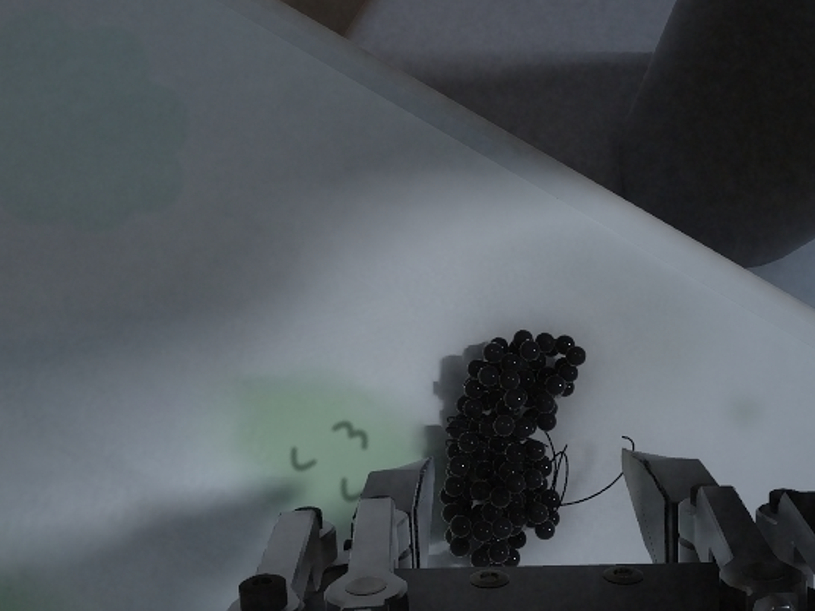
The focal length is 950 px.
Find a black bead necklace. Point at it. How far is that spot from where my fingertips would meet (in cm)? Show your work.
Where the fingertips would meet: at (527, 462), depth ≈ 23.7 cm
Black bead necklace: at (481, 373), depth ≈ 27.2 cm
Forward = object depth − fingertip depth = 27.2 − 23.7 = 3.5 cm
Right of the fingertips ≈ -1.1 cm
Down from the fingertips ≈ -2.2 cm
Distance = √(forward² + right² + down²) = √(3.5² + (-1.1)² + (-2.2)²) = 4.3 cm
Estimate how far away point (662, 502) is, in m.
0.181
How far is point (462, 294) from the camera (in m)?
0.293
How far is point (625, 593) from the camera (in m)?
0.135
